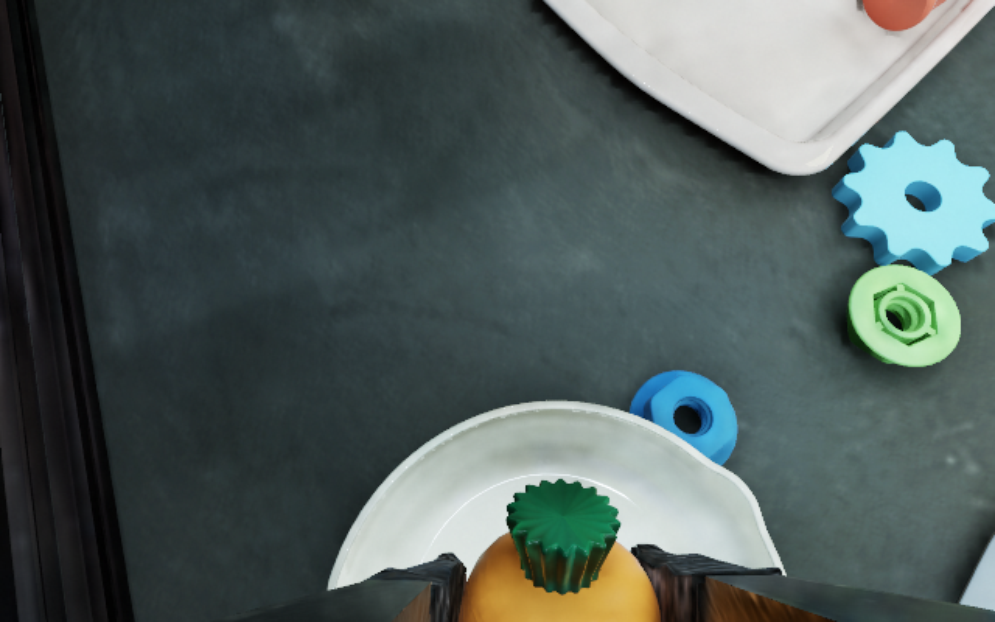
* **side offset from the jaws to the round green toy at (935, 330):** right: 0.130 m
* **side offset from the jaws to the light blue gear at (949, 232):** right: 0.145 m
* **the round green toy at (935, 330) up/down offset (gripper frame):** up: 0.034 m
